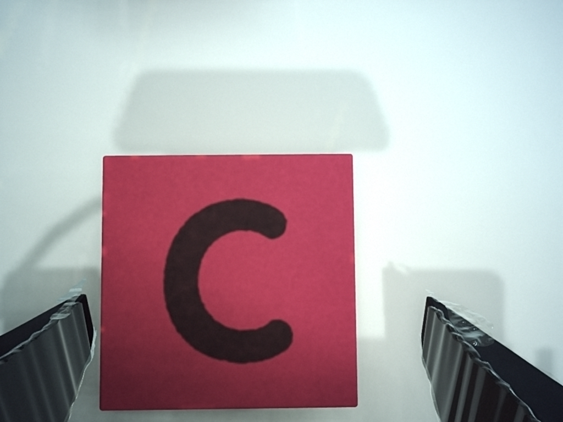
Prompt: What is the direct line distance between the spot at (x=431, y=110) and the red letter block @ (x=230, y=255)? Reply in plain English.
Response: That's roughly 89 mm.

Prompt: From this vantage point, how far off is the red letter block @ (x=230, y=255)? Reply in plain English.
Response: Estimated at 87 mm.

Prompt: Camera-wise, the spot at (x=431, y=110) or the spot at (x=298, y=318), which is closer? Reply in plain English.
Response: The spot at (x=298, y=318) is nearer the lens.

Prompt: distance the spot at (x=257, y=251) and the spot at (x=506, y=179)
Reply in plain English.
Response: Best guess: 94 mm.

Prompt: Tell me how far into the scene the spot at (x=257, y=251) sits, measured from the camera. Reply in plain English.
Response: 87 mm.

